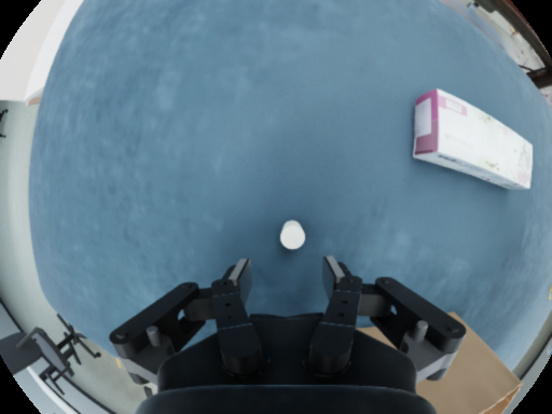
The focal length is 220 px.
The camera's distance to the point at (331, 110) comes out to 7.1 inches.
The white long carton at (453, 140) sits 5.3 inches from the camera.
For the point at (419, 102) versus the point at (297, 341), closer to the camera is the point at (297, 341).
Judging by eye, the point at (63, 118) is 7.6 inches from the camera.
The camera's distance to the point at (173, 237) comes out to 8.2 inches.
